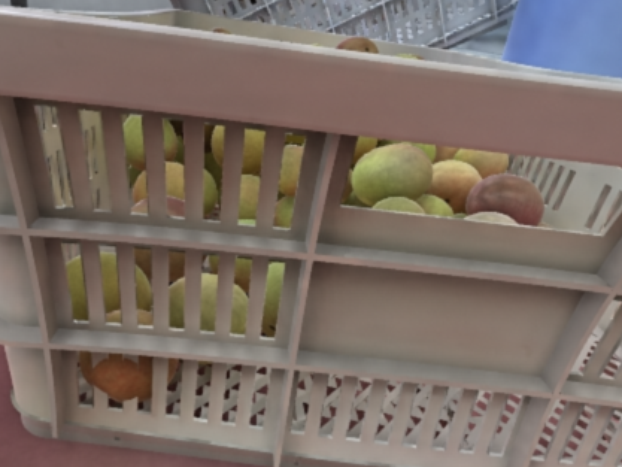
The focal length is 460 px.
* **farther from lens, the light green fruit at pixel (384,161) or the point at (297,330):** light green fruit at pixel (384,161)
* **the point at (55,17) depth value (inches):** 4.2
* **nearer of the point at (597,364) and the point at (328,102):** point at (328,102)
